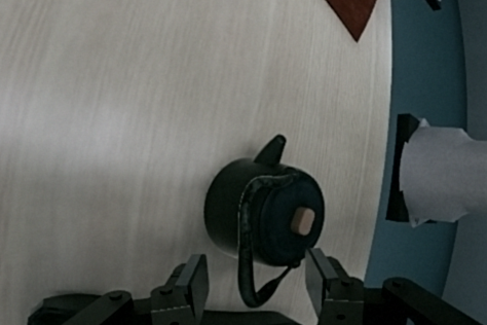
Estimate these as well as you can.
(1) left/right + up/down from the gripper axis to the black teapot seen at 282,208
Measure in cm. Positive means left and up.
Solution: [-1.9, 1.4]
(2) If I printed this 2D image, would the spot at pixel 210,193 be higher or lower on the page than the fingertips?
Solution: Higher
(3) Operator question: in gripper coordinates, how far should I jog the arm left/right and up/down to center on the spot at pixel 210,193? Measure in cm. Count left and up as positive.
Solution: [3.7, 1.9]
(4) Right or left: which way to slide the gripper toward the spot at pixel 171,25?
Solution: left
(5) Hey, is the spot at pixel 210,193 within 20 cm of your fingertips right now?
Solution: Yes
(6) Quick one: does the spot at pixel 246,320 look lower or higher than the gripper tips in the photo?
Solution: Lower
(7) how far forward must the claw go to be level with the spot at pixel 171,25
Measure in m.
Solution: 0.101
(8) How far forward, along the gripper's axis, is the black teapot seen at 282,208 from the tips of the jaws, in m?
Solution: 0.079
